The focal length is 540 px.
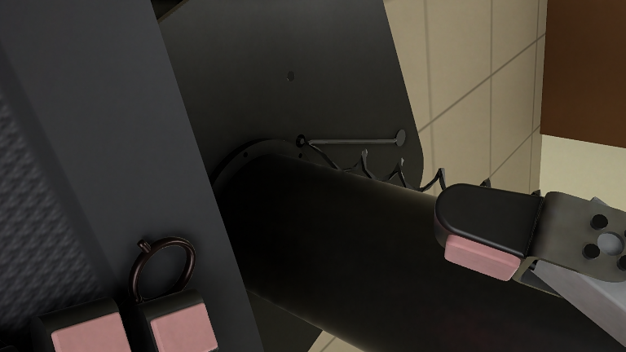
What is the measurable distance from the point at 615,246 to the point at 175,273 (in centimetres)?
16.8

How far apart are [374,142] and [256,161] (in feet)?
0.836

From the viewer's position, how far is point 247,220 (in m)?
0.564

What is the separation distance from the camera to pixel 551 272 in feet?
0.504

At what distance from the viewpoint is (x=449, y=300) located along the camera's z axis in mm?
418

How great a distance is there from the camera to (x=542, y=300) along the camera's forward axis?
38.3 cm

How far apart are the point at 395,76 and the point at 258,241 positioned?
1.327 feet

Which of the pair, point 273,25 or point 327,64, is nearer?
point 273,25

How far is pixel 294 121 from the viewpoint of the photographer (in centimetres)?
68.2

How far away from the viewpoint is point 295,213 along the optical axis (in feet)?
1.747

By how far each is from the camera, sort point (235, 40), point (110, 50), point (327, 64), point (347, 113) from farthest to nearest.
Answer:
point (347, 113)
point (327, 64)
point (235, 40)
point (110, 50)

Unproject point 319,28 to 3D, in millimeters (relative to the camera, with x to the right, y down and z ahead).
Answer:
(9, -187, 679)

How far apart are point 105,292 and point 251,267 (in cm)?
35.9

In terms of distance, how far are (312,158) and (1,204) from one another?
1.847 feet

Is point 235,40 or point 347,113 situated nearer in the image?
point 235,40

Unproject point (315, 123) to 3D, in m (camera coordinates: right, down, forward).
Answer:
(0.003, -0.070, 0.713)

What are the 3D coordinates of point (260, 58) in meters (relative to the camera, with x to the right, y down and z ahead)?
(-0.060, -0.135, 0.615)

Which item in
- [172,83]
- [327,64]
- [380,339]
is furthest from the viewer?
[327,64]

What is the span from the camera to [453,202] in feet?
0.504

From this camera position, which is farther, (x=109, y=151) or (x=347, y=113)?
(x=347, y=113)

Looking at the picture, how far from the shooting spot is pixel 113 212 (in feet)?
0.665

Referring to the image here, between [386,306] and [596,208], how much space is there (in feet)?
1.076

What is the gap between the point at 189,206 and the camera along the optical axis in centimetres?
22.9
